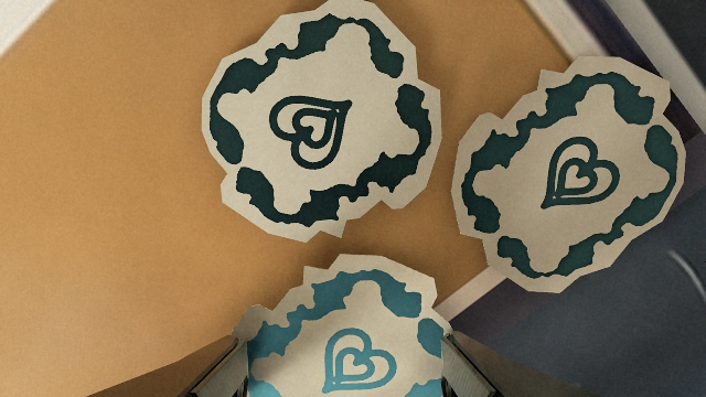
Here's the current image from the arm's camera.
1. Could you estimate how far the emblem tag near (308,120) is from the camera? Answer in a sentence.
The distance from the camera to the emblem tag near (308,120) comes out to 7.1 inches.
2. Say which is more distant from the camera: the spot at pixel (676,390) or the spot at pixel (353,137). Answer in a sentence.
Depth comparison of the spot at pixel (676,390) and the spot at pixel (353,137): the farther is the spot at pixel (676,390).
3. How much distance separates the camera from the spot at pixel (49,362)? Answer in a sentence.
The distance from the camera to the spot at pixel (49,362) comes out to 8.1 inches.
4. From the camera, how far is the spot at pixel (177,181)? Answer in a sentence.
The estimated depth of the spot at pixel (177,181) from the camera is 7.4 inches.
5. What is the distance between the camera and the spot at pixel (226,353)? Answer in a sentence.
Looking through the camera, the spot at pixel (226,353) is about 6.5 inches away.
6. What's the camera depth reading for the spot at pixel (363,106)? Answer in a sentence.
The camera depth at the spot at pixel (363,106) is 7.1 inches.
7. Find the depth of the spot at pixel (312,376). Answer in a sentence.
From the viewpoint of this photo, the spot at pixel (312,376) is 7.5 inches away.
